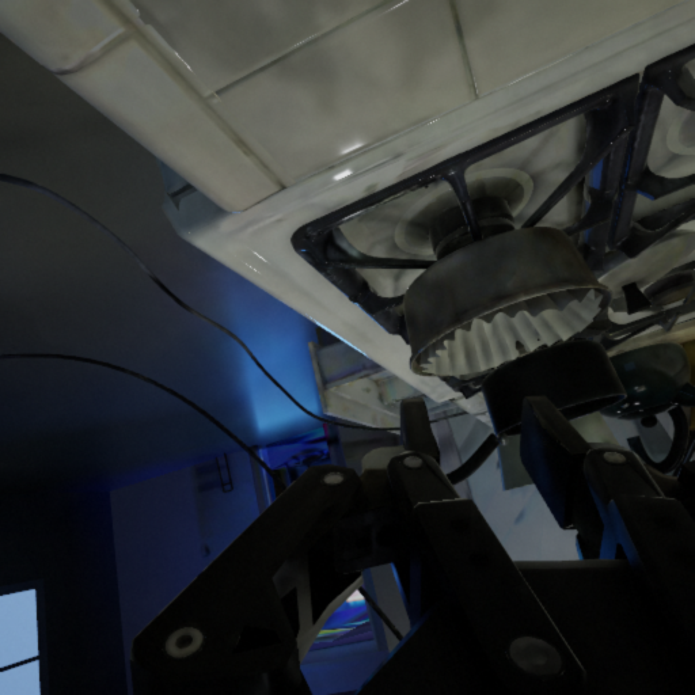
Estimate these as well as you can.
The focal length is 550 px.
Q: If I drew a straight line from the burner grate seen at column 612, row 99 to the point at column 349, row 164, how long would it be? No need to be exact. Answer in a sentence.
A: The direct distance between the burner grate seen at column 612, row 99 and the point at column 349, row 164 works out to 0.16 m.
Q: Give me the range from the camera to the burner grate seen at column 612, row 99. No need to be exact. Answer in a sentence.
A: The range from the camera to the burner grate seen at column 612, row 99 is 0.31 m.
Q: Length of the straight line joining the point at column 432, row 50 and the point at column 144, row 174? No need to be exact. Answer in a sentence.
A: The distance separating the point at column 432, row 50 and the point at column 144, row 174 is roughly 1.54 m.
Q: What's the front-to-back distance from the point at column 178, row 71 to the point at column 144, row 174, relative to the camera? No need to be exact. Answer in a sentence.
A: From the viewpoint, the point at column 144, row 174 is farther than the point at column 178, row 71 by approximately 1.38 m.
